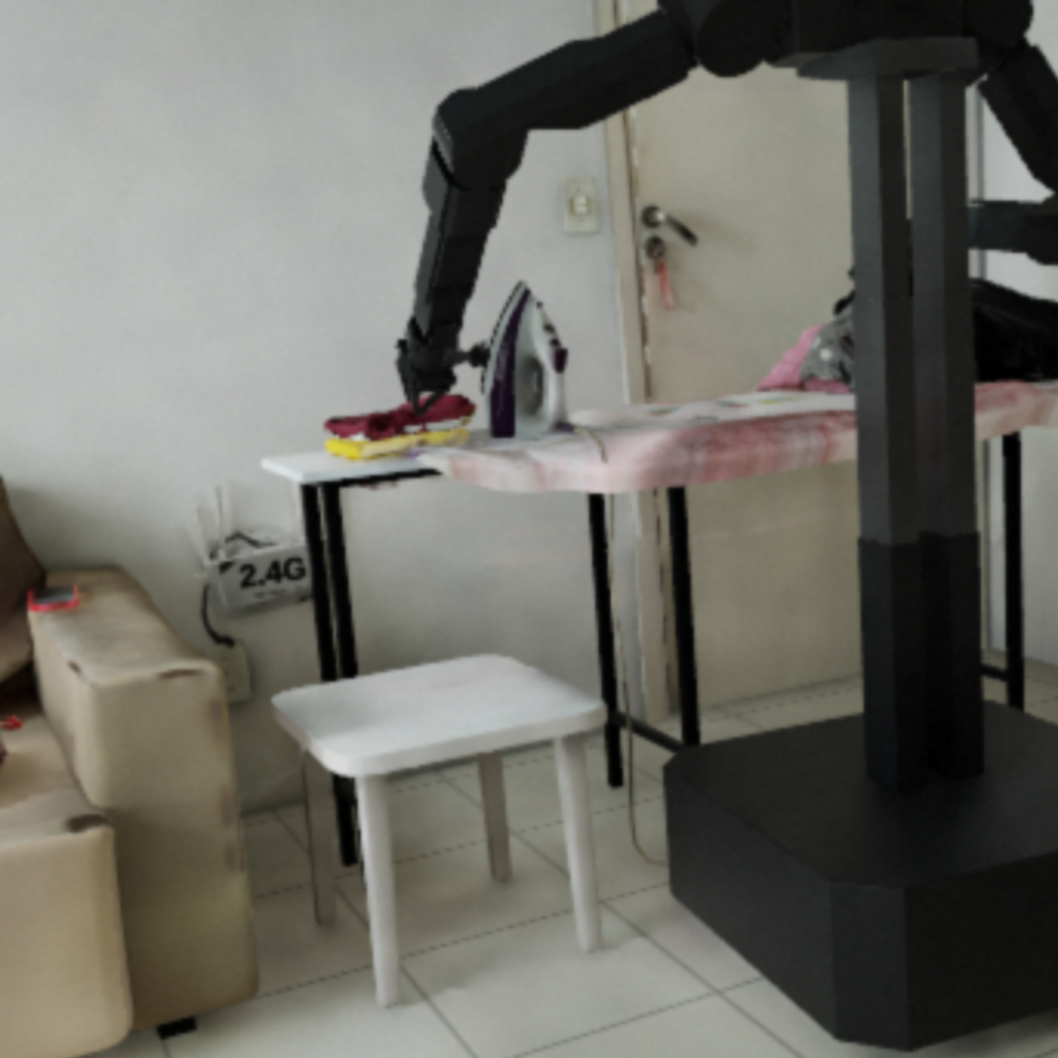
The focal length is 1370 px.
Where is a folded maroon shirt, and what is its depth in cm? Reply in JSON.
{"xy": [448, 408], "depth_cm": 221.7}
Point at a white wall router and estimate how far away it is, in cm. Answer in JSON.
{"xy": [282, 575], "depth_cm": 269.1}
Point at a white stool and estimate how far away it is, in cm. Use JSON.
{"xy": [439, 701], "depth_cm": 204.8}
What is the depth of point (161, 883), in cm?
179.7
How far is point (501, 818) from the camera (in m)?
2.294
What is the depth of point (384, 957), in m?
1.907
